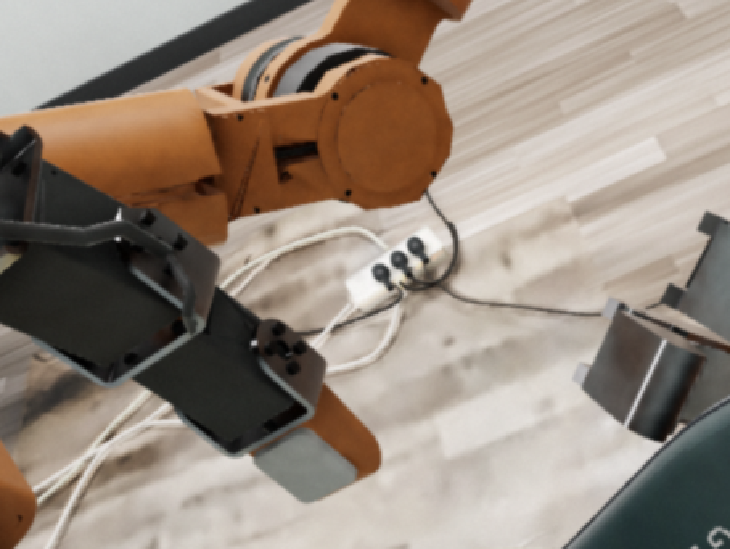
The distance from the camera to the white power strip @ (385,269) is 1.820m.
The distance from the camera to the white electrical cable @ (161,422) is 1.887m.
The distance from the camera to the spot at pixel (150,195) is 0.412m.
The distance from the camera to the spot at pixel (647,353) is 0.281m.
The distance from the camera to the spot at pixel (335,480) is 0.282m.
